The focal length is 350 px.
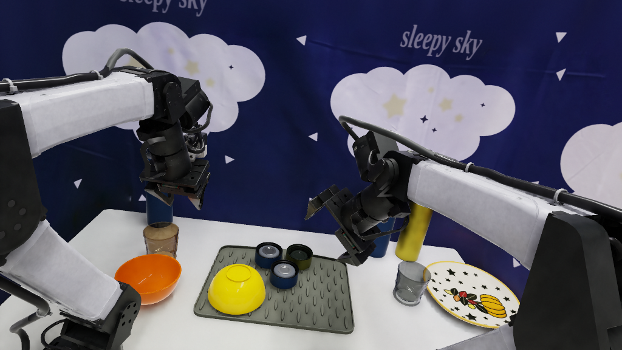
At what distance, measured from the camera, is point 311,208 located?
1.959ft

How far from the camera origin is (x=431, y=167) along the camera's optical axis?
1.297 feet

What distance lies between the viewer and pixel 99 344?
0.481 meters

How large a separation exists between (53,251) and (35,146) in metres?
0.120

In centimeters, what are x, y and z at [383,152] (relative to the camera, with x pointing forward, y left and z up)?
(50.9, -10.7, 3.3)

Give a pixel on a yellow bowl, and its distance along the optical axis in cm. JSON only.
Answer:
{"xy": [230, 295], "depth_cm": 66.8}

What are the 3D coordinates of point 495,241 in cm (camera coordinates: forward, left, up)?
(31.7, -17.0, -6.1)

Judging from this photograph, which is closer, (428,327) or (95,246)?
(428,327)

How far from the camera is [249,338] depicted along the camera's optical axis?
0.633 meters

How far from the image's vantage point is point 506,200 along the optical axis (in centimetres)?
30.8

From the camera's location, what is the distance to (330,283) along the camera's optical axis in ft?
2.635

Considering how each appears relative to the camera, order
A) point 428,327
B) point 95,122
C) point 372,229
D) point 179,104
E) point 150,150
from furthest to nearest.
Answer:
point 428,327
point 372,229
point 150,150
point 179,104
point 95,122

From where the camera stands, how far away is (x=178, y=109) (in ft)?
1.647

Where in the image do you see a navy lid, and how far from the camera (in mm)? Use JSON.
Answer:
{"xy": [280, 268], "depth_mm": 772}

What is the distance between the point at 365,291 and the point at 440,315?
16.9cm

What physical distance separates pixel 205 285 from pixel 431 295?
501 millimetres

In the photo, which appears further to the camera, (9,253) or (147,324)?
(147,324)

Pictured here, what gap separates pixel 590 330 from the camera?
224mm

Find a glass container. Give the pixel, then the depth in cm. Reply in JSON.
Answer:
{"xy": [407, 290], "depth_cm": 75.6}

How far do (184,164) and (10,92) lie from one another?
0.925 feet
